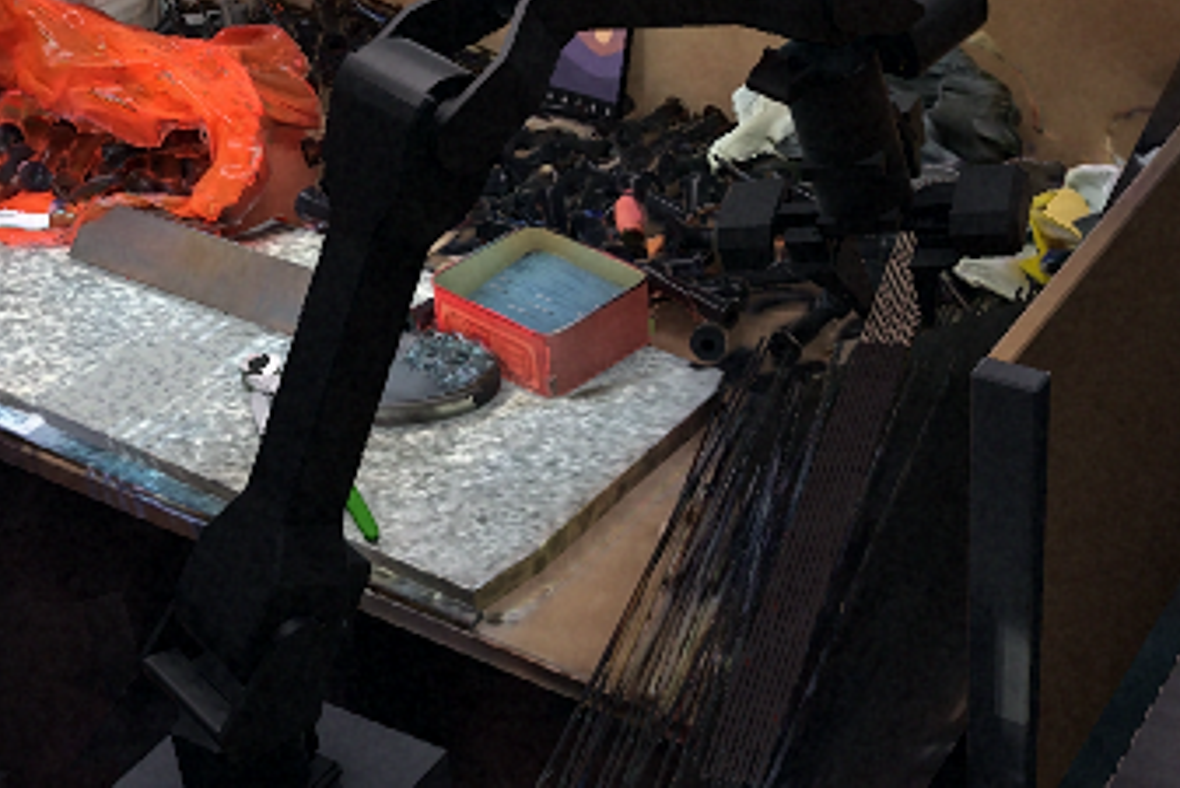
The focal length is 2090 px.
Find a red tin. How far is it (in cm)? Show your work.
Pixel: (582, 362)
Opposite edges: (481, 343), (631, 262)
Apparent span = √((631 − 481)² + (343 − 262)²) = 170 px
True span ≈ 11.6 cm
Depth = focal length × true span ÷ apparent span = 2090 × 11.6 ÷ 170 = 142.6 cm
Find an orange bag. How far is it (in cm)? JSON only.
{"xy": [78, 50], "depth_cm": 155.3}
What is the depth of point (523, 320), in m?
1.411
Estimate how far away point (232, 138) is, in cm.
153.3
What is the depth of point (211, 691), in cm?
101.8
